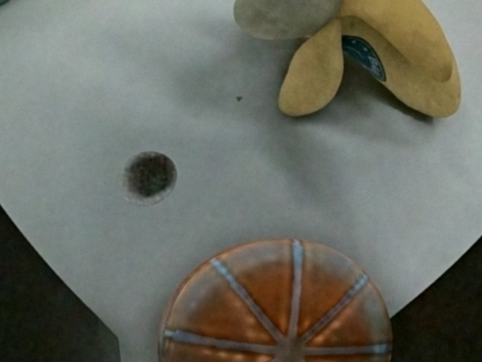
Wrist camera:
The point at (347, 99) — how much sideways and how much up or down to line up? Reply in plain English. Getting the TCP in line with the point at (347, 99) takes 2.0 inches right and 3.4 inches up.
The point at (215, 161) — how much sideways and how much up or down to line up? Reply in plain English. Getting the TCP in line with the point at (215, 161) takes 0.4 inches left and 2.2 inches up.
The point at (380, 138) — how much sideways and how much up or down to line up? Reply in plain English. Getting the TCP in line with the point at (380, 138) takes 2.4 inches right and 2.6 inches up.
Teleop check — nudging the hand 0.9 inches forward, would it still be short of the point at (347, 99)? yes
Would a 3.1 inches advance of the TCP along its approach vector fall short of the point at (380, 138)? no
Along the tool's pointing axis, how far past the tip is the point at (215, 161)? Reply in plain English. The along-axis distance from the fingertips to the point at (215, 161) works out to 1.6 inches.
